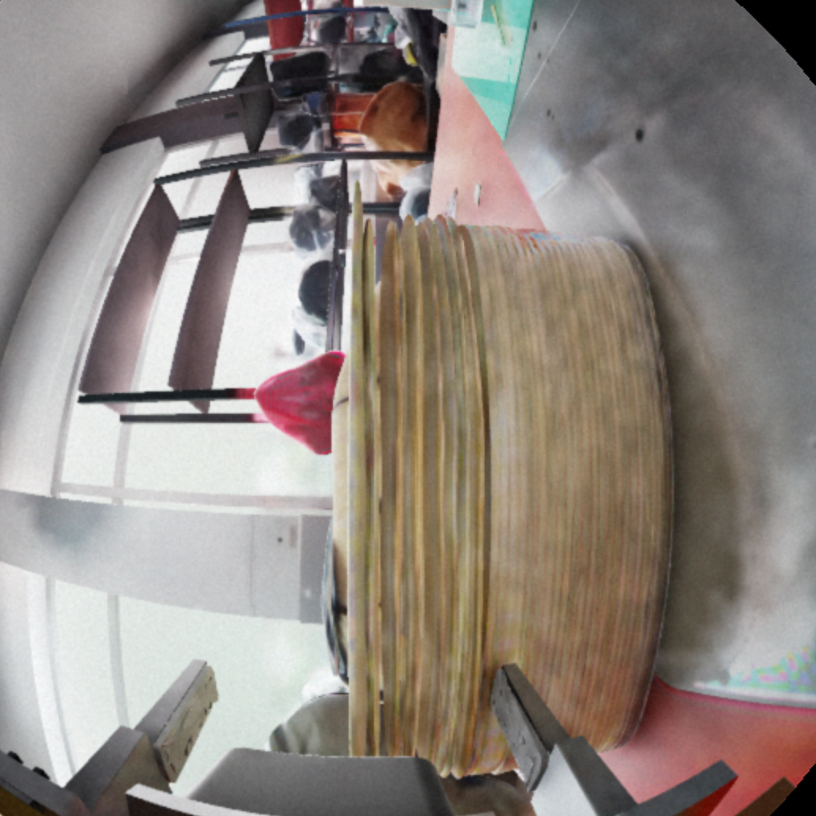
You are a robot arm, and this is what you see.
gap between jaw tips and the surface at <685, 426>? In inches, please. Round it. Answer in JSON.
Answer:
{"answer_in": 6}
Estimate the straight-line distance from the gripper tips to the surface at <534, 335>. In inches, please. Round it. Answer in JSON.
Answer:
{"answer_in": 5}
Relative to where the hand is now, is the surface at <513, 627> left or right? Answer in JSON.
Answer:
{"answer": "right"}
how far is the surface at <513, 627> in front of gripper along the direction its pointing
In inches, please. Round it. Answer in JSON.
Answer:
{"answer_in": 1}
